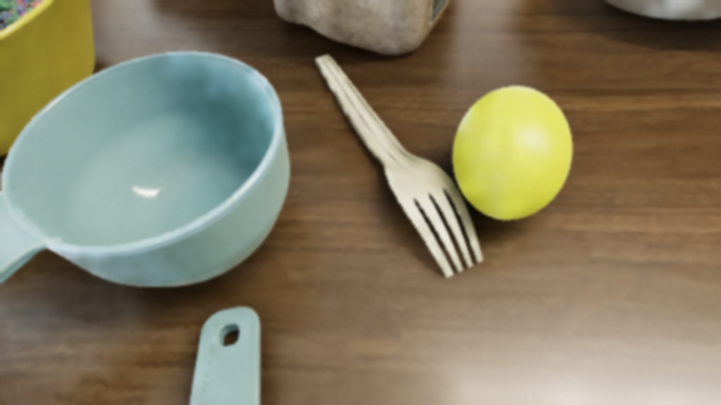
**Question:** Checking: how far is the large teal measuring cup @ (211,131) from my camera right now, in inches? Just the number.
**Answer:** 7.8

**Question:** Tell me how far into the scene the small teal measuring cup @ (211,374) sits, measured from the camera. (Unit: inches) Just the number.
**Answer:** 5.6

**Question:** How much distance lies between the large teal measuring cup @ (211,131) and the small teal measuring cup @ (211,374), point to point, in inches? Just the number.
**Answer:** 4.2

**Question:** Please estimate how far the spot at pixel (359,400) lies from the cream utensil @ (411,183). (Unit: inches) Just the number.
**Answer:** 3.3

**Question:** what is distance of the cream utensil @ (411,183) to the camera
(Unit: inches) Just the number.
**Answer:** 7.1

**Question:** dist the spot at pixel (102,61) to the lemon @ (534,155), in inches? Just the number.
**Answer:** 10.0

